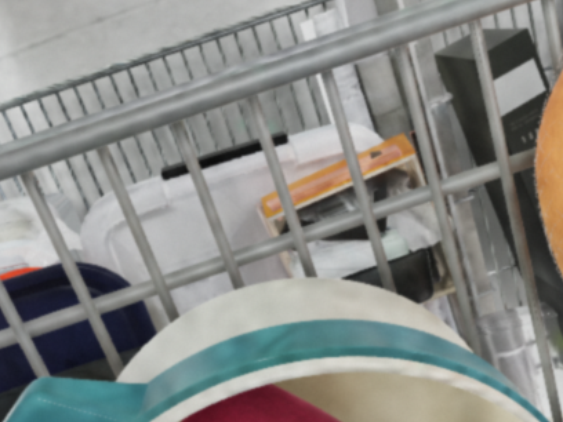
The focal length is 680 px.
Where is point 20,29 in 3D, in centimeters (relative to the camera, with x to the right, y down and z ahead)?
(-31.8, -22.0, 85.3)

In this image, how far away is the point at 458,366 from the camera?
0.13 m

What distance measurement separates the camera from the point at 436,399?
198 millimetres

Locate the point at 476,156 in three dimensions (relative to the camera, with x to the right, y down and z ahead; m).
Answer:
(0.227, -0.063, 0.785)

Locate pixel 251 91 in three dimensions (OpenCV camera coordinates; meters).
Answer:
(-0.007, -0.029, 0.168)

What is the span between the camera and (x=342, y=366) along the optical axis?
0.413 ft

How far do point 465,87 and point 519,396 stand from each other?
61.1 centimetres

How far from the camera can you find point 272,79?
167 millimetres

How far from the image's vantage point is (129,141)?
0.90m

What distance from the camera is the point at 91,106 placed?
0.89 meters

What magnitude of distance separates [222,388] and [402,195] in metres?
0.09

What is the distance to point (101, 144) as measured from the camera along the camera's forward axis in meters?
0.17

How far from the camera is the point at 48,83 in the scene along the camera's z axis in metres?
0.87

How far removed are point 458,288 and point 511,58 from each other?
518mm

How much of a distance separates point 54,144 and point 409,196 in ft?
0.31

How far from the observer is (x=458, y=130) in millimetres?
942
